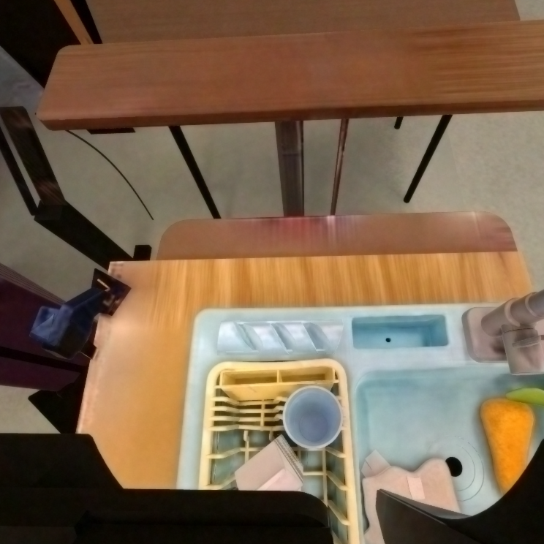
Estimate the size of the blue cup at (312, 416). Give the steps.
True size: about 4.8 cm
Endpoints: (312, 385), (312, 448)
Size in the image = 448 - 385 = 63 px
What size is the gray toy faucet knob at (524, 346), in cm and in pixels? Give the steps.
True size: about 3.7 cm
Endpoints: (524, 329), (524, 374)
Size in the image = 374 - 329 = 45 px
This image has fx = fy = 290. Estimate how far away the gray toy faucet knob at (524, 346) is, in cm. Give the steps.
Distance = focal length * true size / size in the image = 290 * 3.7 / 45 = 23.8 cm
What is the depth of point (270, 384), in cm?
27.3
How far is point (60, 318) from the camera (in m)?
0.321
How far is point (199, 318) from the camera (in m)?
0.303
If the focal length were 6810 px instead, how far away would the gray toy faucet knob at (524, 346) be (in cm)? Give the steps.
Distance = focal length * true size / size in the image = 6810 * 3.7 / 45 = 559.9 cm
